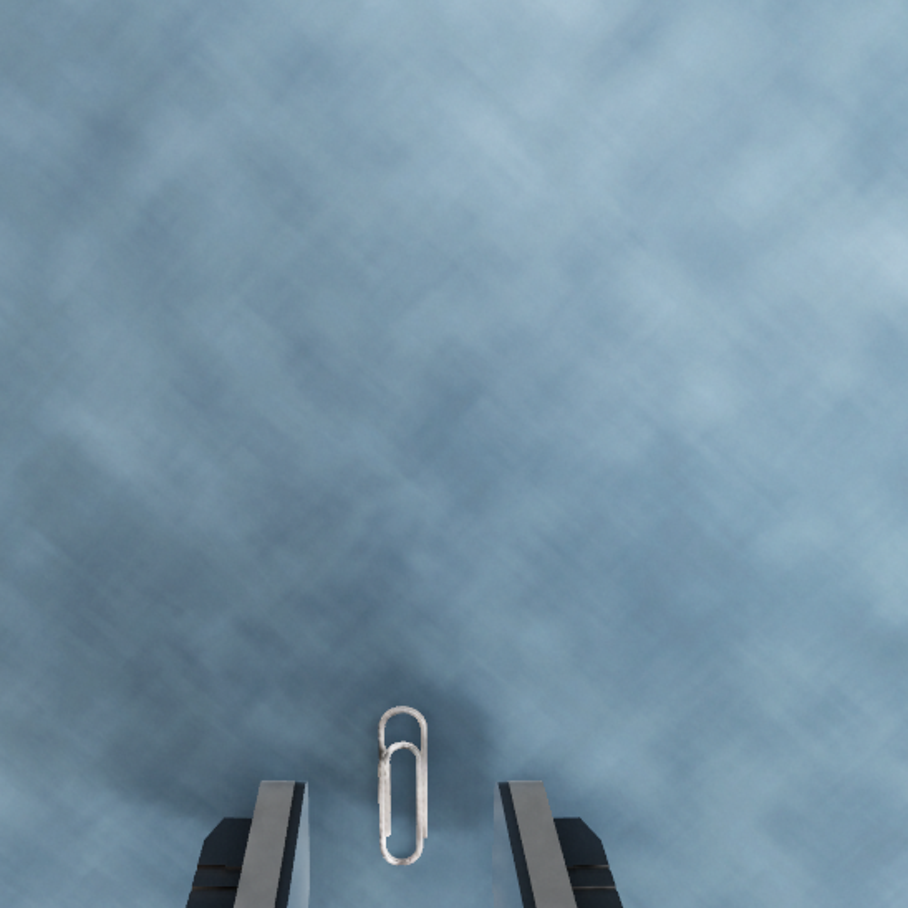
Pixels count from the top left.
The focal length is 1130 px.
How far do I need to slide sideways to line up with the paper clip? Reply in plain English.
Best guess: 0.2 cm to the left.
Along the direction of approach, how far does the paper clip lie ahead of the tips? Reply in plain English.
That'd be 1.7 cm.
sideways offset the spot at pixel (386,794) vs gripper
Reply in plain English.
Estimate: 0.2 cm to the left.
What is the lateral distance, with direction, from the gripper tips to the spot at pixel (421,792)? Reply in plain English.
Roughly 0.3 cm to the right.
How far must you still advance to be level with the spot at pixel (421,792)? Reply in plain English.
1.7 cm or so.
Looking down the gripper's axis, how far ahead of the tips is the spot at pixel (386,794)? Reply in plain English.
Something like 1.7 cm.
